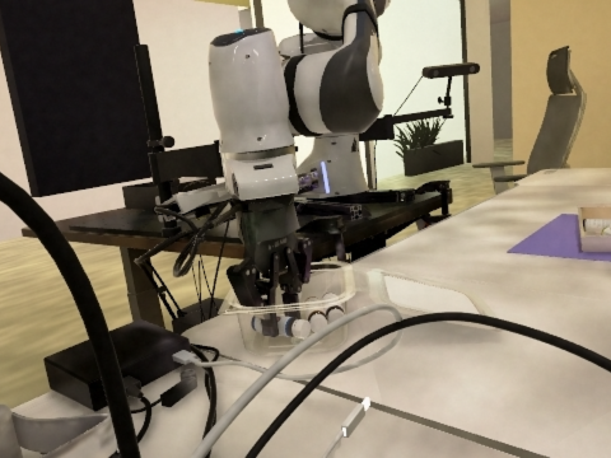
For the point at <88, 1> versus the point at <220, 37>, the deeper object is the point at <88, 1>.
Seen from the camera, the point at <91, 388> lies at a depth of 0.52 metres.
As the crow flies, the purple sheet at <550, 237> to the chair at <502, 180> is 1.27 metres.
